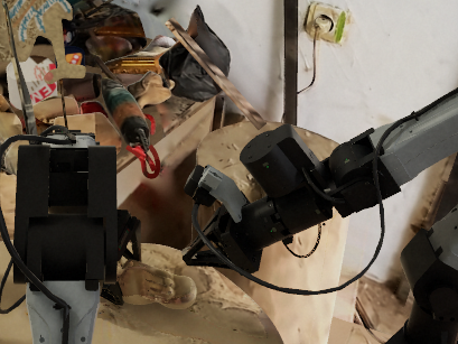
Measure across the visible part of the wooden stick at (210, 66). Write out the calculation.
Real size ≈ 30.6 cm
Opposite edges: (168, 19), (263, 127)
Apparent size = √((263 − 168)² + (127 − 19)²) = 144 px
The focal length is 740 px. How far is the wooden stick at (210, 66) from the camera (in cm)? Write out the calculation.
Distance from the camera = focal length × real size / apparent size = 740 × 30.6 / 144 = 157.2 cm
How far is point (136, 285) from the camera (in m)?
1.014
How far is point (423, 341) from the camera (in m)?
0.952
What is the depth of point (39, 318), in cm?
62.0
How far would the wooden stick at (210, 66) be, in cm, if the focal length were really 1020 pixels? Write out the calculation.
Distance from the camera = focal length × real size / apparent size = 1020 × 30.6 / 144 = 216.8 cm
